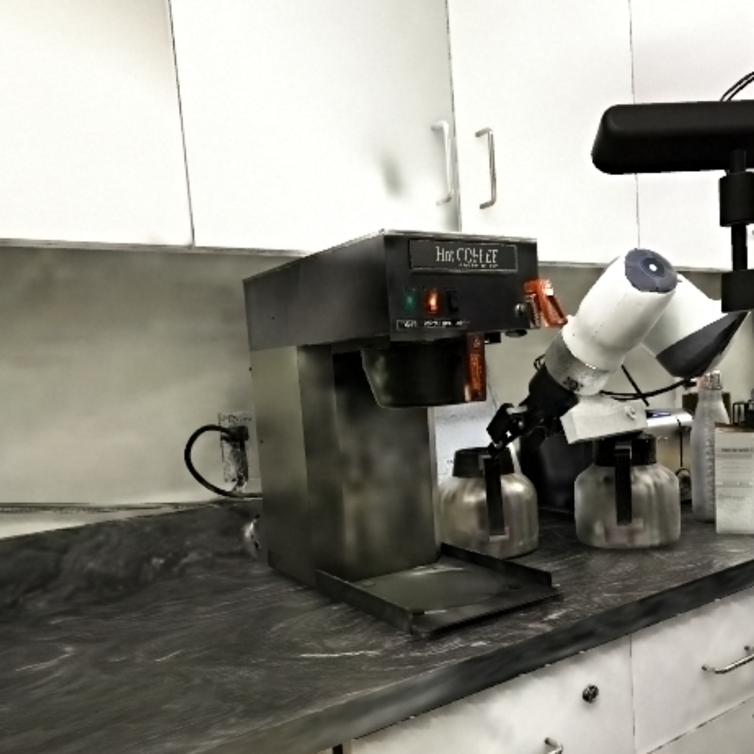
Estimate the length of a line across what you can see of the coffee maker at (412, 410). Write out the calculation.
Actual span ≈ 44.8 cm
Edge pixels: (399, 228), (429, 638)
Apparent span = √((429 − 399)² + (638 − 228)²) = 411 px
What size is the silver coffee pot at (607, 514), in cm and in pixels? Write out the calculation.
Actual span ≈ 16.7 cm
Edge pixels: (627, 440), (627, 549)
Apparent span = 549 − 440 = 109 px
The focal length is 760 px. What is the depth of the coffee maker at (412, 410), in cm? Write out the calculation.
Depth = focal length × actual span / apparent span = 760 × 44.8 / 411 = 82.8 cm
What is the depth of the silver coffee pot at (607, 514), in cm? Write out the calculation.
Depth = focal length × actual span / apparent span = 760 × 16.7 / 109 = 116.4 cm
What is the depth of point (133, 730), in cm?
65.6
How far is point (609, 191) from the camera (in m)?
1.273
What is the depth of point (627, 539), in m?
1.150
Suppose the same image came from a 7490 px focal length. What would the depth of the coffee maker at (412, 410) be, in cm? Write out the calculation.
Depth = focal length × actual span / apparent span = 7490 × 44.8 / 411 = 816.4 cm
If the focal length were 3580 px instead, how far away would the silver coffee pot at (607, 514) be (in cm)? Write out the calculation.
Depth = focal length × actual span / apparent span = 3580 × 16.7 / 109 = 548.5 cm
